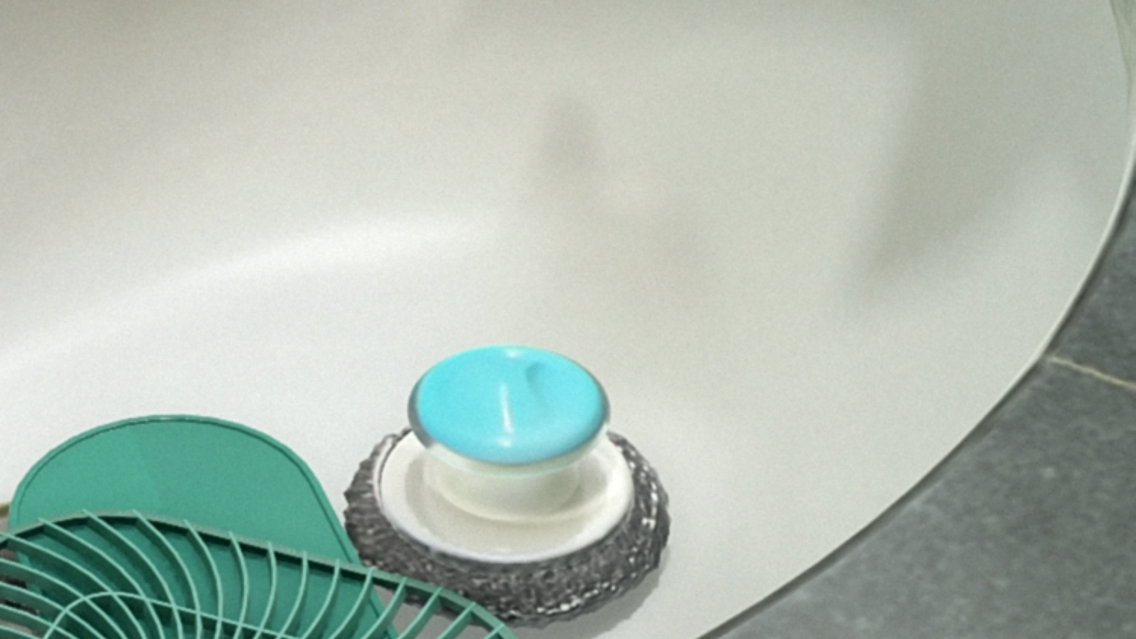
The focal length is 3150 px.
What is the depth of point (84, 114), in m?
0.946
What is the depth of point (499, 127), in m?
0.968
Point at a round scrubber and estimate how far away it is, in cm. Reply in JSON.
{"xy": [471, 517], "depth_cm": 84.4}
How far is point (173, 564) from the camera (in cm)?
84.8
